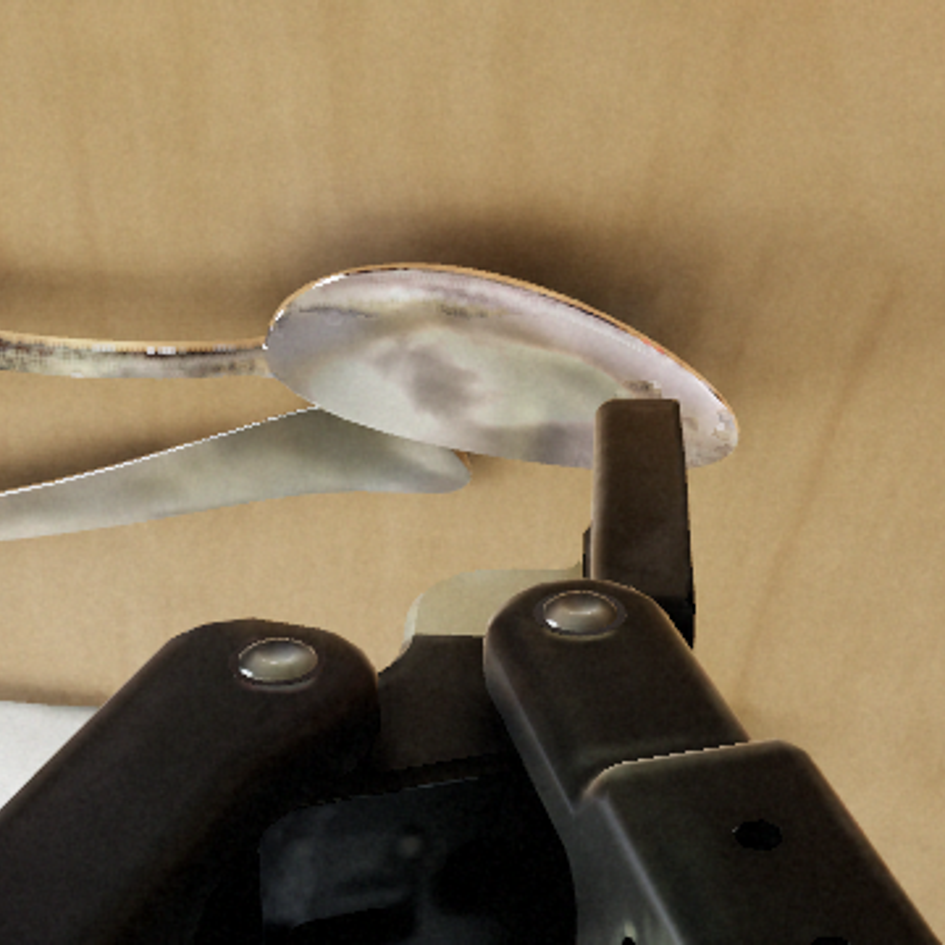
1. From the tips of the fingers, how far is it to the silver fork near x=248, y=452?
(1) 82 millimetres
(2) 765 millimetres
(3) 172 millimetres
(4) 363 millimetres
3
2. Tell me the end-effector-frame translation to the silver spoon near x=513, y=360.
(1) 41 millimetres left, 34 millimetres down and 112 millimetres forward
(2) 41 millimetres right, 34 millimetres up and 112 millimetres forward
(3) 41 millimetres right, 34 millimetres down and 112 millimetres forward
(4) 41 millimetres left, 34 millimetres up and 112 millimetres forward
1
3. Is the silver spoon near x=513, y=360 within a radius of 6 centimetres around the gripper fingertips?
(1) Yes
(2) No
2
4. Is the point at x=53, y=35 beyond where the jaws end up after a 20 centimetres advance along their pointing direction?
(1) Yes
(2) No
2
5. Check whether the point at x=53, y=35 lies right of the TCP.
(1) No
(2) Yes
1
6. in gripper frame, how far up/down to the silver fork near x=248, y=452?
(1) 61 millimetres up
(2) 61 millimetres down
2
